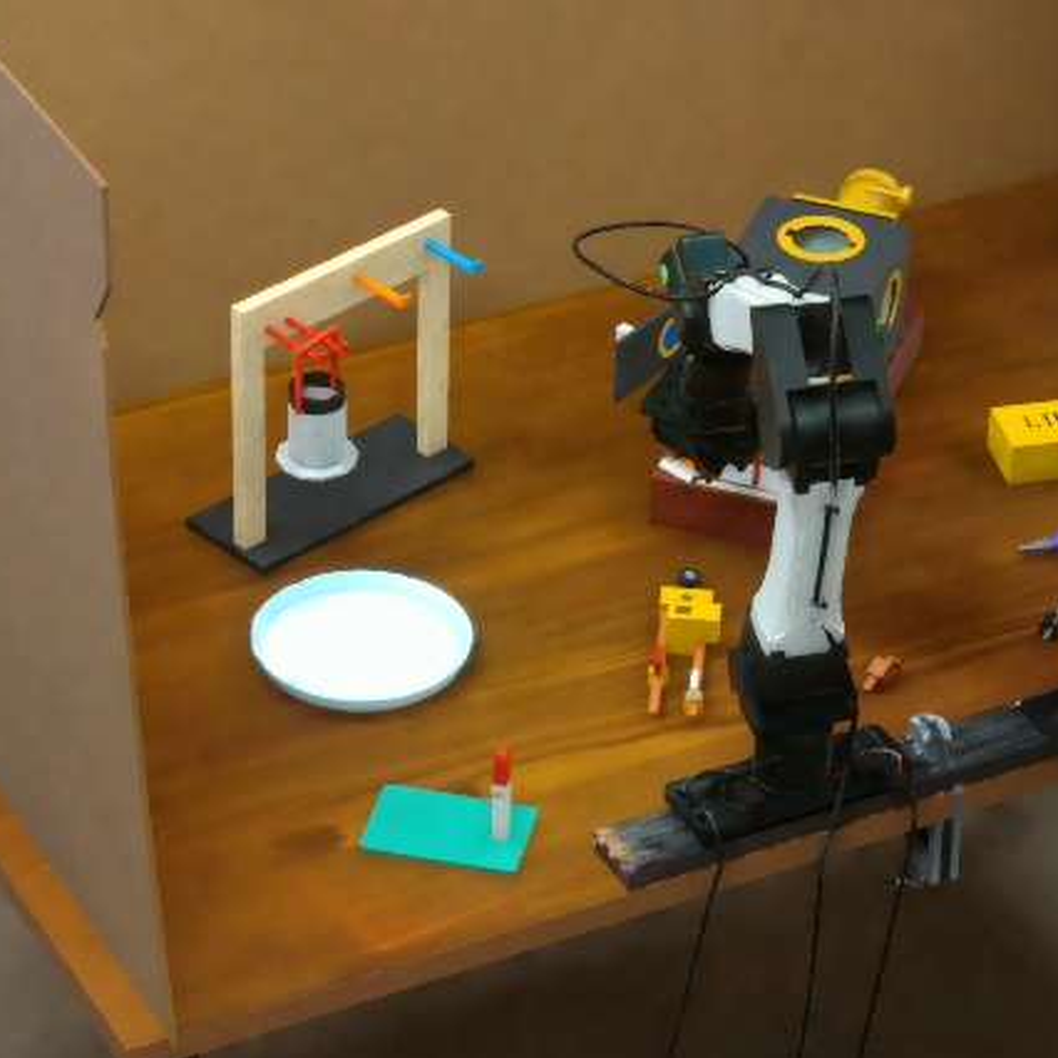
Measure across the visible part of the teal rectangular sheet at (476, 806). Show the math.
Actual size ~ 12.8 cm
Edge pixels: (382, 791), (538, 816)
Size in the image = sqrt((538 - 382)**2 + (816 - 791)**2) = 158 px
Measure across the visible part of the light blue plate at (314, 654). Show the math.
Actual size ~ 18.3 cm
Edge pixels: (251, 642), (471, 642)
Size in the image = 471 - 251 = 220 px
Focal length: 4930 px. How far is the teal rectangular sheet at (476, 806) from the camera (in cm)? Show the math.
Distance from the camera = focal length * actual size / size in the image = 4930 * 12.8 / 158 = 399.4 cm
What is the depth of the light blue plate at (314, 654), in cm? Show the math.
Distance from the camera = focal length * actual size / size in the image = 4930 * 18.3 / 220 = 410.1 cm
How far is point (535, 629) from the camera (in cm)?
416.8
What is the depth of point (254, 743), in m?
4.023
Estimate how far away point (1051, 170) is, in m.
4.818
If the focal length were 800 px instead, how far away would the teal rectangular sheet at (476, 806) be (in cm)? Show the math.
Distance from the camera = focal length * actual size / size in the image = 800 * 12.8 / 158 = 64.8 cm
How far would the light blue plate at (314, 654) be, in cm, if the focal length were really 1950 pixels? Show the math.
Distance from the camera = focal length * actual size / size in the image = 1950 * 18.3 / 220 = 162.2 cm
